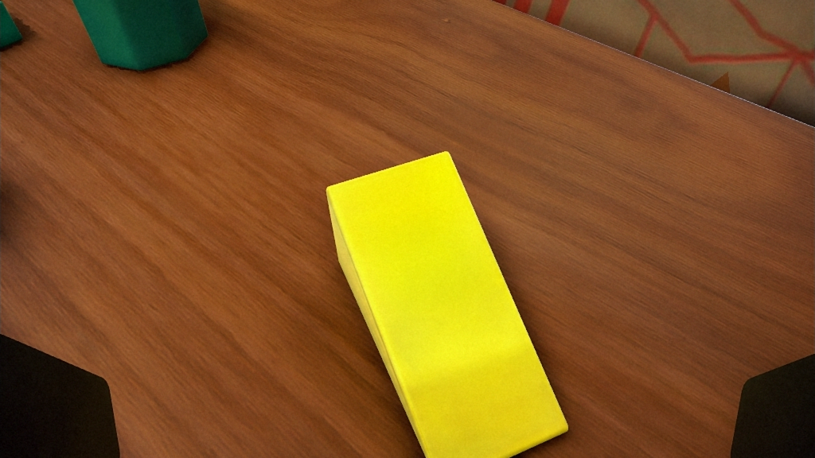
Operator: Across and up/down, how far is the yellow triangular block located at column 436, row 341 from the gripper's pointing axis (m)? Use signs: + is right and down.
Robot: [0.004, 0.013]
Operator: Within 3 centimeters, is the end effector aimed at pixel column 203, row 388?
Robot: No.
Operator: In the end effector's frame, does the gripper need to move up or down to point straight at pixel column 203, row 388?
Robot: down
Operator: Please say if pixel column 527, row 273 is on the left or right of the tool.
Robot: right
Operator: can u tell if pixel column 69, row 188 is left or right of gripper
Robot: left
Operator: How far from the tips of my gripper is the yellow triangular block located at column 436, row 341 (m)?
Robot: 0.048
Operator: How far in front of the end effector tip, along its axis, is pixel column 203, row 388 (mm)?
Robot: 49
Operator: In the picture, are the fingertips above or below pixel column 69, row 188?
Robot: Below.
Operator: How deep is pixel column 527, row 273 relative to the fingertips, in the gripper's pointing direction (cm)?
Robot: 7.4
